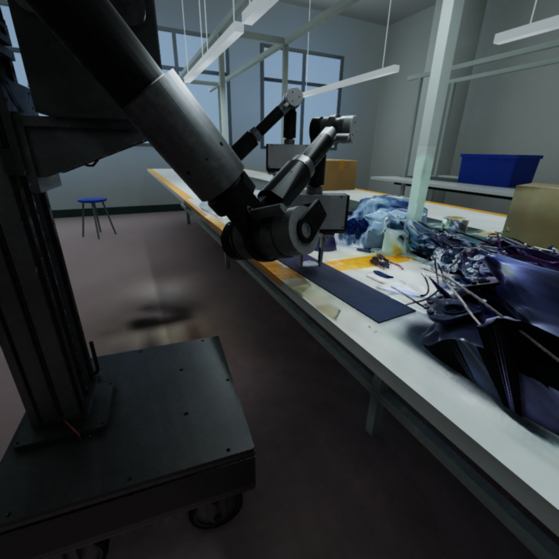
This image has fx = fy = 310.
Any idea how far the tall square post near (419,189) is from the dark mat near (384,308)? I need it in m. ~0.463 meters
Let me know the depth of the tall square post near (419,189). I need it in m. ~0.884 meters
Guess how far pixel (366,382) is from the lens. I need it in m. ~1.193 meters
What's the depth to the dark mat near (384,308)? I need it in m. ~0.604 meters
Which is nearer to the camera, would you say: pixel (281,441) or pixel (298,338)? Pixel (281,441)
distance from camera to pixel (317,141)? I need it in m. ~0.585 meters
